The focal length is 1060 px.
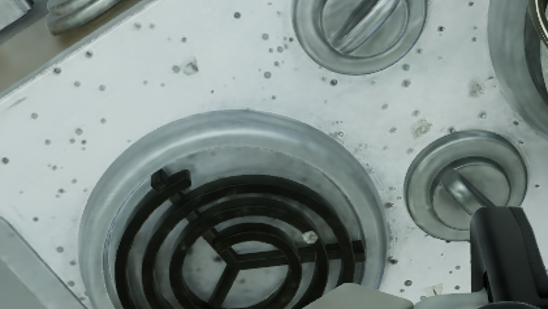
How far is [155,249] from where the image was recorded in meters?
0.440

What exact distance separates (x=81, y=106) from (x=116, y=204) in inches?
1.68

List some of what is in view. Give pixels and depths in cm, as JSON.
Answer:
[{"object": "hob knob", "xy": [371, 17], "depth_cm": 40.0}]

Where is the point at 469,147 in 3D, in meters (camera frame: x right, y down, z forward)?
(0.082, -0.003, 0.446)

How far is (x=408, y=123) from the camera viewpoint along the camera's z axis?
0.445 meters

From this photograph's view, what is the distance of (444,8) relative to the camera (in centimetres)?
42.4

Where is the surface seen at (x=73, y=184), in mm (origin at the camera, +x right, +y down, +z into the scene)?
(-84, 13, 444)

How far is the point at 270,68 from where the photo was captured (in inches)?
16.87

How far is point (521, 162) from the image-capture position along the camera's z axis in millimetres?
453

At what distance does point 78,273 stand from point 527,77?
20.9cm

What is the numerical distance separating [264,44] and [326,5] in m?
0.032

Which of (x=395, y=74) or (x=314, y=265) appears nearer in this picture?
(x=395, y=74)

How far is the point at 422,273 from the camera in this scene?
47.9 centimetres

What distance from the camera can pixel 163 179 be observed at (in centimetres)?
42.9

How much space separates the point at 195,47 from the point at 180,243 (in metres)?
0.082

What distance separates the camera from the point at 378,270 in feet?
1.519
